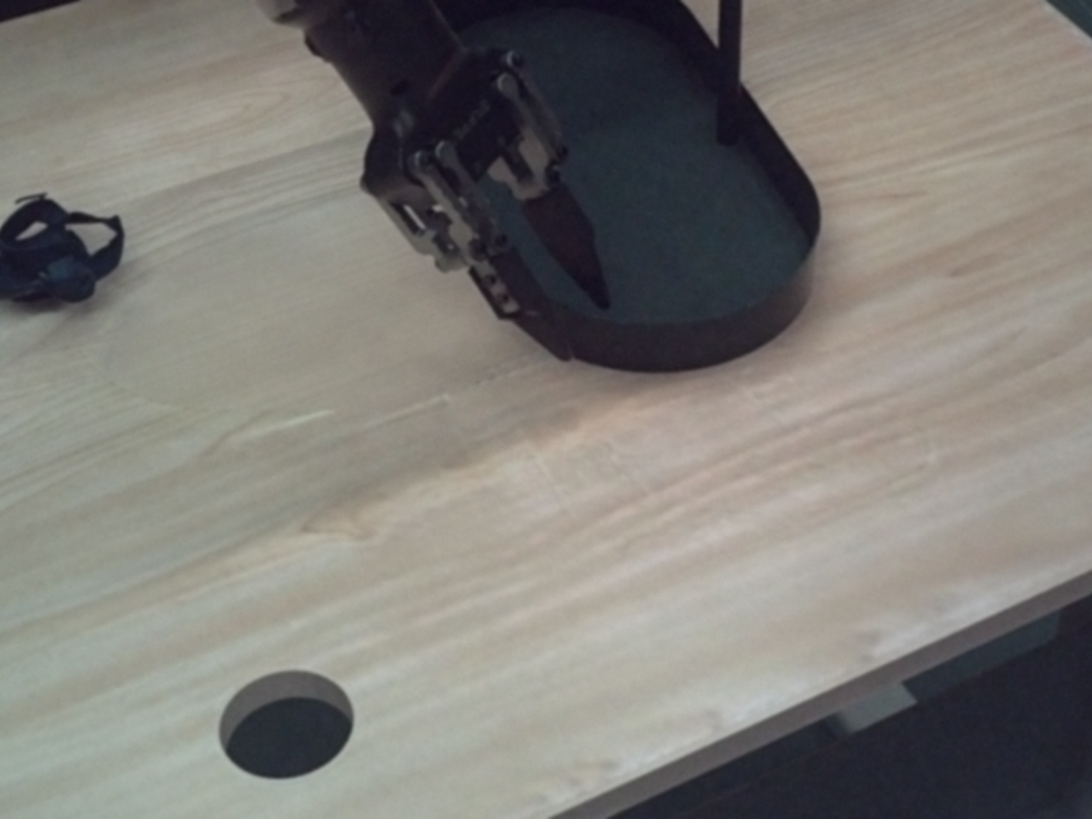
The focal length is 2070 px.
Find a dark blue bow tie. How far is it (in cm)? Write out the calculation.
Location: (47, 259)
Opposite edges: (25, 196), (32, 301)
Span in pixels = sqrt((32 - 25)^2 + (301 - 196)^2) = 105 px
Actual span ≈ 5.0 cm
Depth = focal length * actual span / span in pixels = 2070 * 5.0 / 105 = 98.6 cm
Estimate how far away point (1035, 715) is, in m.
1.20
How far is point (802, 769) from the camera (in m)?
1.10
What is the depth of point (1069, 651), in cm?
117.1
